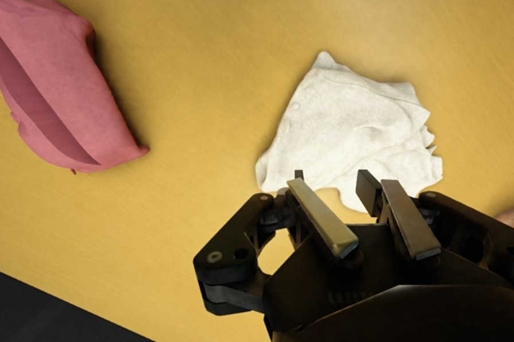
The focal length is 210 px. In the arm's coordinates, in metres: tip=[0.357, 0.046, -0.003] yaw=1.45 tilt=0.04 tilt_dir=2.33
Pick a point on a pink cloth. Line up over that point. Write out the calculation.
Pink cloth: pixel (57, 46)
Going straight down, the gripper lands at: (314, 151)
Offset right in the image ≈ -0.255 m
Offset up in the image ≈ 0.115 m
Image right, in the arm's axes = (cos(yaw), sin(yaw)) = (cos(1.45), sin(1.45)) = (0.121, 0.993)
Image up, in the arm's axes = (-sin(yaw), cos(yaw)) = (-0.993, 0.121)
Move = offset right × image right + offset up × image up = -0.255 × (0.121, 0.993) + 0.115 × (-0.993, 0.121) = (-0.145, -0.239) m
Target = tip + move = (0.357, 0.046) + (-0.145, -0.239) = (0.212, -0.193) m
Distance to move = √((-0.145)² + (-0.239)²) = 0.280 m
Lined up before moving (within 0.02 m)? 0.280 ≥ 0.02, so no
